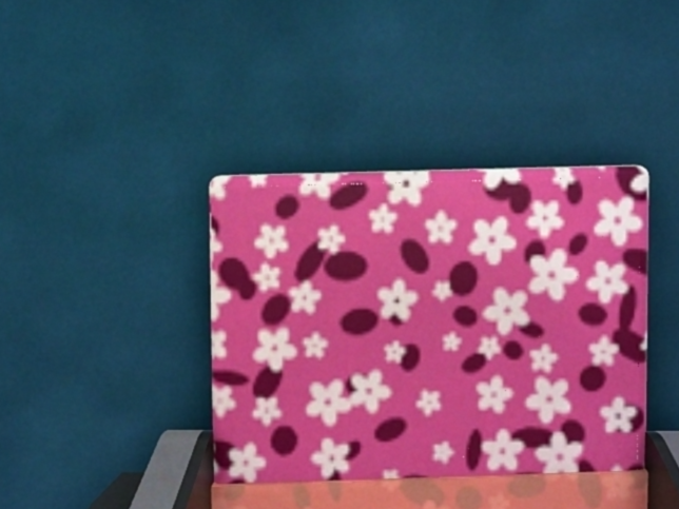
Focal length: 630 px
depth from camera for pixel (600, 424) 3.3in.
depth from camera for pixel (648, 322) 3.8in.
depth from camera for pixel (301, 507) 3.4in.
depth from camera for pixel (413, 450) 3.3in.
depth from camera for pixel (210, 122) 3.9in.
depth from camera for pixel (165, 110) 3.9in.
